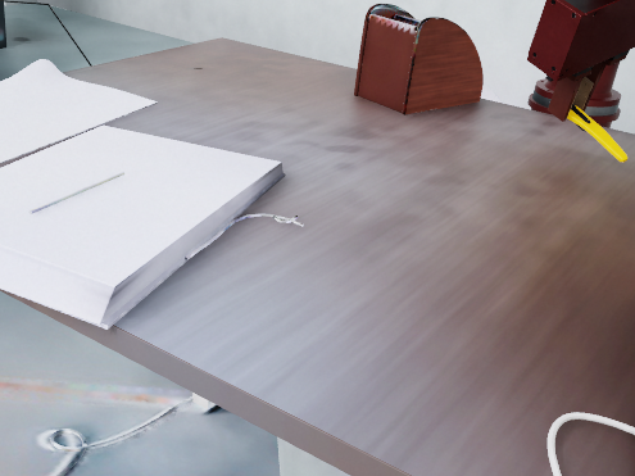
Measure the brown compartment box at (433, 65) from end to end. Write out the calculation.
Real size: about 18.0 cm
Edges: (359, 53), (483, 73)
Size in the image = sqrt((483 - 359)^2 + (73 - 53)^2) = 126 px
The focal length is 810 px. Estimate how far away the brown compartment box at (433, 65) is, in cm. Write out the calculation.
Distance = focal length * real size / size in the image = 810 * 18.0 / 126 = 115.7 cm
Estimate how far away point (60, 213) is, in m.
0.677
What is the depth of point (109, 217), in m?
0.678
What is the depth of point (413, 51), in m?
1.044
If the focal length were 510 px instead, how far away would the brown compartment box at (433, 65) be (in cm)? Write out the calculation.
Distance = focal length * real size / size in the image = 510 * 18.0 / 126 = 72.9 cm
